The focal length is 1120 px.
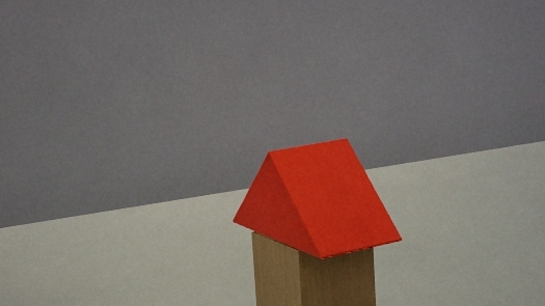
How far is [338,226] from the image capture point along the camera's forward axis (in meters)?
0.294

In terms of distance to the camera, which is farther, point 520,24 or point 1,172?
point 520,24

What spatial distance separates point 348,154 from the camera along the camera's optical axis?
31.0cm

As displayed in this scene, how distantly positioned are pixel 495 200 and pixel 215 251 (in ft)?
0.567

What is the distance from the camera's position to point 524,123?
88.8cm

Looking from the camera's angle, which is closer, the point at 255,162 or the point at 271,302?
the point at 271,302

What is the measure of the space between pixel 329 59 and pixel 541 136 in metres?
0.202

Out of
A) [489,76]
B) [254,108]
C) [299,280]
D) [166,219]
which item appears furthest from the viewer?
[489,76]

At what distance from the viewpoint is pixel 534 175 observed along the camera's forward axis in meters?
0.698

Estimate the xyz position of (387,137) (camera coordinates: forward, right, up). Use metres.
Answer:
(0.840, 0.087, 0.012)

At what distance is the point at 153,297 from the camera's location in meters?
0.511

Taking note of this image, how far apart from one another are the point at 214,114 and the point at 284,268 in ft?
1.586

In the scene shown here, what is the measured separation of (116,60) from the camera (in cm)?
74.8

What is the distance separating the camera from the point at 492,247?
55.3cm

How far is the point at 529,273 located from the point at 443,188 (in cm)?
17.5

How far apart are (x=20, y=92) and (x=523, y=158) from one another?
1.100 feet

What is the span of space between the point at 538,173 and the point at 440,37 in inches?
6.99

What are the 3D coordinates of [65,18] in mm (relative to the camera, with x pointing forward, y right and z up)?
(730, -134, 88)

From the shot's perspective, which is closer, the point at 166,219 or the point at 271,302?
the point at 271,302

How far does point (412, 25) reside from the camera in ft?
2.732

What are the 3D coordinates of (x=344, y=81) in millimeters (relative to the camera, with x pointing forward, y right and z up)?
(818, 52, 52)

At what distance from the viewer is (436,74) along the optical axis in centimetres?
84.8

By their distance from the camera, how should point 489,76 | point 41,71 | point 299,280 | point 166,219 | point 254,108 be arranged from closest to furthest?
point 299,280 → point 166,219 → point 41,71 → point 254,108 → point 489,76
